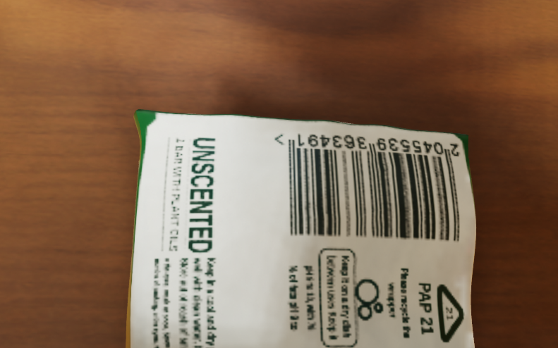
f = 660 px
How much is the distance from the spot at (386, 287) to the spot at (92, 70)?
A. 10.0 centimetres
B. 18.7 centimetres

A.

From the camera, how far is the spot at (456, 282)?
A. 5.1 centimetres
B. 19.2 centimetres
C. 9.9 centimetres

C.

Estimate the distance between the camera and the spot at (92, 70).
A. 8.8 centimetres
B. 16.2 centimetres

B.

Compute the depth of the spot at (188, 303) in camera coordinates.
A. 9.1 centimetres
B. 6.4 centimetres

A.

